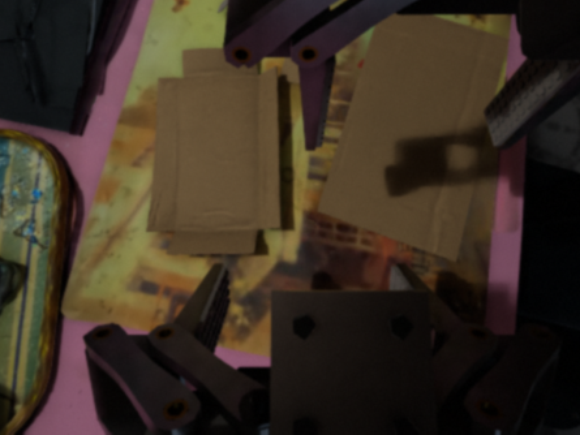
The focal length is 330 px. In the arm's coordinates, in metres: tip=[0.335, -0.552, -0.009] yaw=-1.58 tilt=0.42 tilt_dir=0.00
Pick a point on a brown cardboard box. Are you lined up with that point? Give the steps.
Brown cardboard box: at (211, 192)
Going straight down, the gripper lands at: (302, 268)
Error right in the image ~ -0.075 m
Error up in the image ~ 0.061 m
Image right, in the arm's axes = (cos(yaw), sin(yaw)) = (cos(-1.58), sin(-1.58)) = (-0.009, -1.000)
Image up, in the arm's axes = (-sin(yaw), cos(yaw)) = (1.000, -0.009)
Move = error right * image right + error up * image up = -0.075 * (-0.009, -1.000) + 0.061 * (1.000, -0.009) = (0.062, 0.074) m
Goal = tip + move = (0.335, -0.552) + (0.062, 0.074) = (0.397, -0.478) m
Distance to move = sqrt(0.062**2 + 0.074**2) = 0.097 m
Lined up (within 0.02 m)? 0.097 >= 0.02, so no
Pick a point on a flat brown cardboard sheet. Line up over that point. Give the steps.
Flat brown cardboard sheet: at (407, 65)
Going straight down, the gripper lands at: (302, 268)
Error right in the image ~ 0.093 m
Error up in the image ~ 0.176 m
Image right, in the arm's axes = (cos(yaw), sin(yaw)) = (cos(-1.58), sin(-1.58)) = (-0.009, -1.000)
Image up, in the arm's axes = (-sin(yaw), cos(yaw)) = (1.000, -0.009)
Move = error right * image right + error up * image up = 0.093 * (-0.009, -1.000) + 0.176 * (1.000, -0.009) = (0.175, -0.095) m
Goal = tip + move = (0.335, -0.552) + (0.175, -0.095) = (0.510, -0.647) m
Distance to move = sqrt(0.175**2 + (-0.095)**2) = 0.199 m
Already lined up (within 0.02 m)? 0.199 >= 0.02, so no
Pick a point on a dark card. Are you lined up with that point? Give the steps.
Dark card: at (58, 52)
Going straight down, the gripper lands at: (302, 268)
Error right in the image ~ -0.209 m
Error up in the image ~ 0.181 m
Image right, in the arm's axes = (cos(yaw), sin(yaw)) = (cos(-1.58), sin(-1.58)) = (-0.009, -1.000)
Image up, in the arm's axes = (-sin(yaw), cos(yaw)) = (1.000, -0.009)
Move = error right * image right + error up * image up = -0.209 * (-0.009, -1.000) + 0.181 * (1.000, -0.009) = (0.183, 0.207) m
Goal = tip + move = (0.335, -0.552) + (0.183, 0.207) = (0.518, -0.345) m
Distance to move = sqrt(0.183**2 + 0.207**2) = 0.276 m
Lined up (within 0.02 m)? 0.276 >= 0.02, so no
